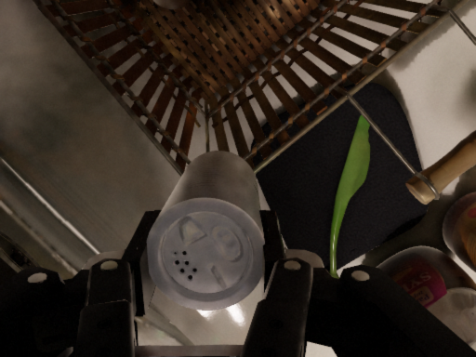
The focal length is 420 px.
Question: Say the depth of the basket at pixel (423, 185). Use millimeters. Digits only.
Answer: 262

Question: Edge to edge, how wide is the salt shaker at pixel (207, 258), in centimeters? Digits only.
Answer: 3.8

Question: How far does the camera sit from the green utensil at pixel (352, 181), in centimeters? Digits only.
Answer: 36.3

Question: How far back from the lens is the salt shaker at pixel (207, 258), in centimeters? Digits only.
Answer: 14.5

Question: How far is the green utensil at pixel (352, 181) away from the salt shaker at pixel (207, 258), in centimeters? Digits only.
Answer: 24.4

